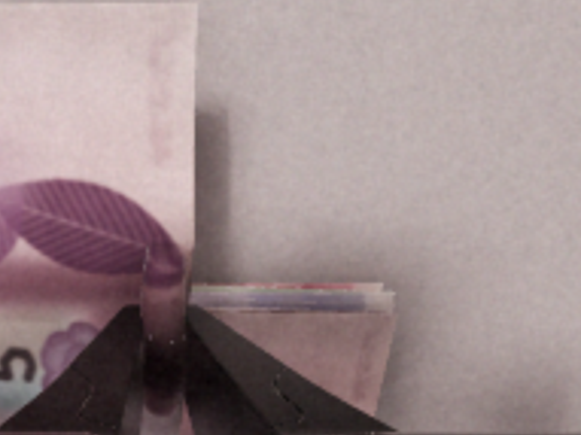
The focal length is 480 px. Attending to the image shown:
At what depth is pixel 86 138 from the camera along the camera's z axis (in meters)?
0.090

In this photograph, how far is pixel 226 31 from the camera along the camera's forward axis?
0.436ft

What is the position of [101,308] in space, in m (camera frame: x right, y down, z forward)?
(-0.043, 0.021, 0.101)

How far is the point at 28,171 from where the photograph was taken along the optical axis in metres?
0.087

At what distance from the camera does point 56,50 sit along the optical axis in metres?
0.085

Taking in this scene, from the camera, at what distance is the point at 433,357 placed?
0.192 meters

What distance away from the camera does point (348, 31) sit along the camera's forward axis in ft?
0.479

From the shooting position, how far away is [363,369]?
164 mm

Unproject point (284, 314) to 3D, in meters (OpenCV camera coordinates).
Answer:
(-0.005, 0.029, 0.149)

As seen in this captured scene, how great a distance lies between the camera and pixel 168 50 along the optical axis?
3.64 inches

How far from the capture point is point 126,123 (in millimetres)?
92
